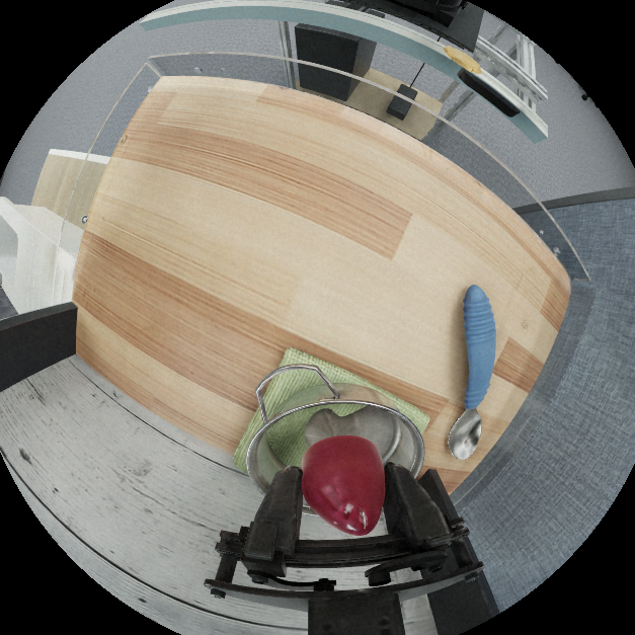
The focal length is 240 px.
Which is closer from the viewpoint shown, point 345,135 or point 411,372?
point 345,135

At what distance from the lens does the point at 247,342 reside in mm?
135

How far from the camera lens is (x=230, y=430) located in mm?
148

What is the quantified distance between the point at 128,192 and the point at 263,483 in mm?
210

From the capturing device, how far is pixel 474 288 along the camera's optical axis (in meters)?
0.120

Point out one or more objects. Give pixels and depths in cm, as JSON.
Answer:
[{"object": "spoon", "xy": [467, 437], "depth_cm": 14.9}, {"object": "silver pan", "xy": [377, 422], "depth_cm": 13.6}]

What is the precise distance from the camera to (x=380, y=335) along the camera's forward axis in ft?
0.439

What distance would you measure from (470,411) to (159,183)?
264 mm

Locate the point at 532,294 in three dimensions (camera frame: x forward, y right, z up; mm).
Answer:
(128, 161, 17)

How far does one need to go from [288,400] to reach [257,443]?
0.095ft

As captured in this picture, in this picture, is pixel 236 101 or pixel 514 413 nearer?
pixel 236 101

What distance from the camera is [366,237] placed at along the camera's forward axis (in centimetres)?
12.3

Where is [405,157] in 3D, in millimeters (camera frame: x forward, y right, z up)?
(112, 51, 94)

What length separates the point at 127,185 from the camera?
11.2 centimetres

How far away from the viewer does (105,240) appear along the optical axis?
120 mm

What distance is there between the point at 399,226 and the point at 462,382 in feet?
0.368

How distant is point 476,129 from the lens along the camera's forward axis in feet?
1.929
